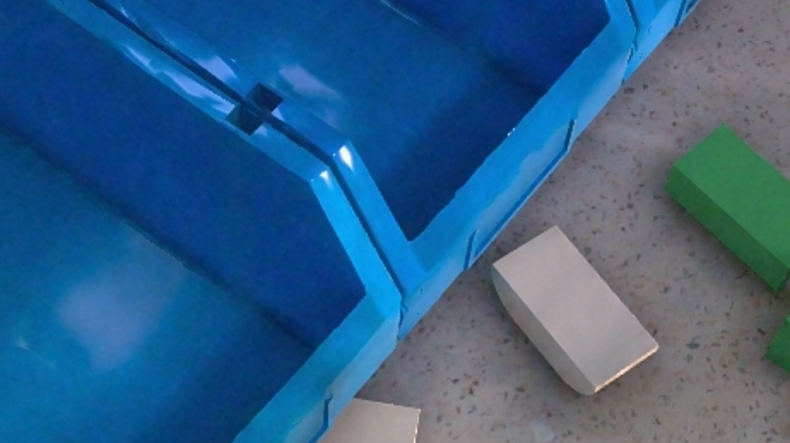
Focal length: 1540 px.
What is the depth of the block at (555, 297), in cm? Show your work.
Real size ≈ 6.5 cm
Edge pixels: (514, 249), (621, 374)
Size in pixels = √((621 - 514)² + (374 - 249)²) = 165 px
Depth = focal length · real size / size in pixels = 1540 · 6.5 / 165 = 60.7 cm
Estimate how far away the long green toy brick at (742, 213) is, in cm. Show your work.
Real size ≈ 3.7 cm
Edge pixels: (718, 241), (778, 172)
Size in pixels = √((778 - 718)² + (241 - 172)²) = 91 px
Depth = focal length · real size / size in pixels = 1540 · 3.7 / 91 = 62.6 cm
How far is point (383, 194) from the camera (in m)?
0.626
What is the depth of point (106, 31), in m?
0.512
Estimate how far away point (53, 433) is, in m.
0.558
